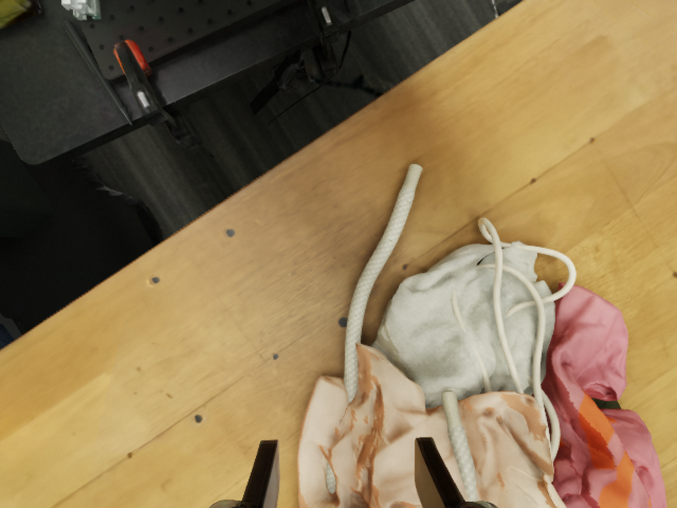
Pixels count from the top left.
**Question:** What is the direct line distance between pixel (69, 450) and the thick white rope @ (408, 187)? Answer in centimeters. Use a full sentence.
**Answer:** Measured point to point, pixel (69, 450) and the thick white rope @ (408, 187) are 39 cm apart.

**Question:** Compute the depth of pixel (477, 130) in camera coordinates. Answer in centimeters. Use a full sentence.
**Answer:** Pixel (477, 130) has a depth from the camera of 33 cm.

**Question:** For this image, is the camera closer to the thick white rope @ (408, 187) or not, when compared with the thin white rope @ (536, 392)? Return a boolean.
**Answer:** False

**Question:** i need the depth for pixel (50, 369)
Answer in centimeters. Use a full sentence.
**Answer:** From the viewpoint of this photo, pixel (50, 369) is 32 cm away.

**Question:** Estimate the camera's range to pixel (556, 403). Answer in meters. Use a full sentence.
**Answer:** The estimated depth of pixel (556, 403) from the camera is 0.26 m.

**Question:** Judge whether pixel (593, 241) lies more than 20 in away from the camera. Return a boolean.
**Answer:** False

